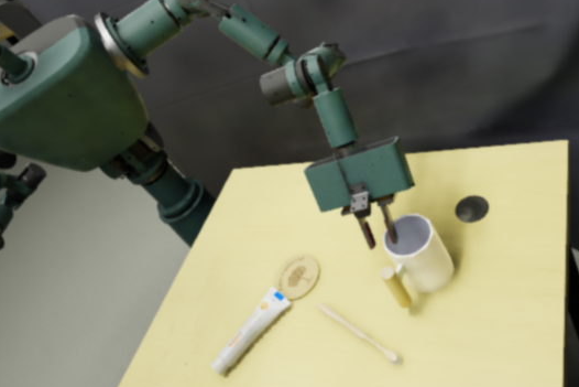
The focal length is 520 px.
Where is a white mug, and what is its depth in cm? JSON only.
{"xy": [427, 273], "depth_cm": 81.4}
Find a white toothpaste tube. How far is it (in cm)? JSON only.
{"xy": [233, 348], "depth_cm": 92.4}
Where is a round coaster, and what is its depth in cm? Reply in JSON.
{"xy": [295, 287], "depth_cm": 98.6}
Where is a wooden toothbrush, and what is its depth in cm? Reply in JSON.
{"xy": [350, 326], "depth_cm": 85.9}
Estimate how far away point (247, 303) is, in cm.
102.4
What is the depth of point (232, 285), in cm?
107.9
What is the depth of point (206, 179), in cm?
212.7
